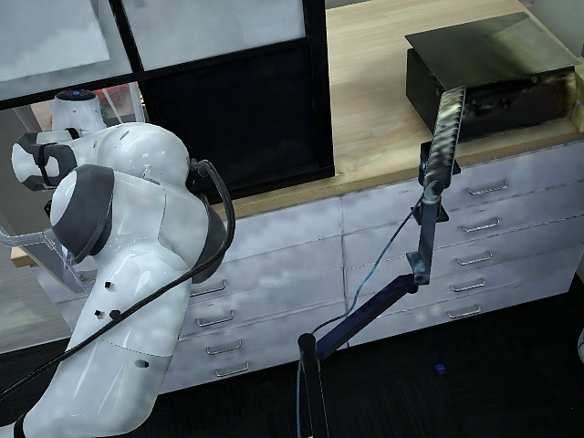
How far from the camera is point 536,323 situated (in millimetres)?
2161

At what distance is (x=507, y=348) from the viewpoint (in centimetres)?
210.6

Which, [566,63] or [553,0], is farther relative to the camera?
[553,0]

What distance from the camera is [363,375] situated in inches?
82.27

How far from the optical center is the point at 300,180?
1499 mm

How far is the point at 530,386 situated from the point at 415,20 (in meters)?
1.24

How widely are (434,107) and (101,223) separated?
1045 mm

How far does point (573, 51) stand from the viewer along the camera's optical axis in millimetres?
1989

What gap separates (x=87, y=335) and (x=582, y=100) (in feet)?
4.47

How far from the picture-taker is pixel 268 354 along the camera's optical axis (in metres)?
1.98

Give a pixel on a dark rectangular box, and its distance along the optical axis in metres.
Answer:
(462, 54), 1.522 metres

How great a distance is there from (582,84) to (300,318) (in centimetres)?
98.8

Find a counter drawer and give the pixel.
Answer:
[276,224]

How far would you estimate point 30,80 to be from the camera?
117.4 cm

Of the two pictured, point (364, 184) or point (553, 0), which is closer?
point (364, 184)

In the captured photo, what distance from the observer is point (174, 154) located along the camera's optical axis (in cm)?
79.7

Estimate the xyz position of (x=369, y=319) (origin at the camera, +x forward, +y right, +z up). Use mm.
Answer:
(789, 98, -128)

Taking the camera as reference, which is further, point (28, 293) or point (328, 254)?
point (28, 293)

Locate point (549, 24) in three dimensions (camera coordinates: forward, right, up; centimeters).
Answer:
(208.8, 86.6, 65.5)
